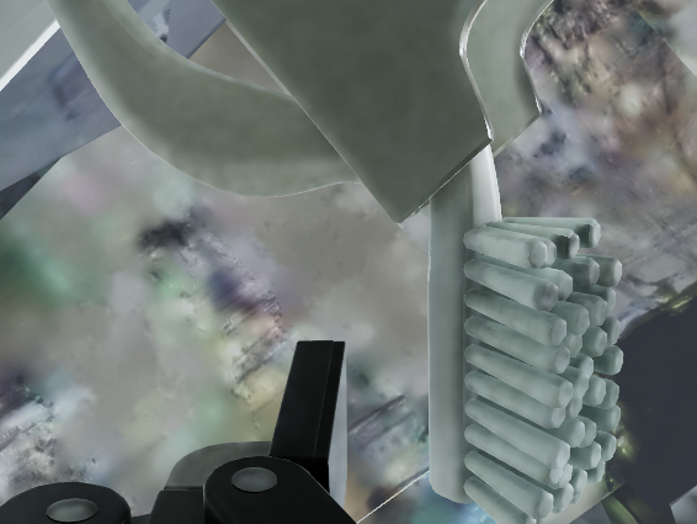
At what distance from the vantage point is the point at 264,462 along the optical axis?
121 millimetres

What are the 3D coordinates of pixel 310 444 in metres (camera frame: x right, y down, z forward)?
(-0.004, 0.021, 0.130)

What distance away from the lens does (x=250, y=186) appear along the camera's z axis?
265mm

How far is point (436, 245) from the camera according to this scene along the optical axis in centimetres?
23.5

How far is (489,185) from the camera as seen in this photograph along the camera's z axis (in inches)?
9.13

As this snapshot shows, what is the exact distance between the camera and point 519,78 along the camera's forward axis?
0.291 meters

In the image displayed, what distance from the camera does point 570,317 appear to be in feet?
0.714

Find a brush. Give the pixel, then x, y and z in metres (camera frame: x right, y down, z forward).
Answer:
[495, 323], at (0.030, 0.013, 0.230)

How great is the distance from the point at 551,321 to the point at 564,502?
1.71 inches

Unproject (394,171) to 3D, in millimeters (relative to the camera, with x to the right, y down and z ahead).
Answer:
(9, -18, 217)

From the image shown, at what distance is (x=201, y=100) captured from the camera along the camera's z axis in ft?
0.866

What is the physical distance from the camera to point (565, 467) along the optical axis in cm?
22.9
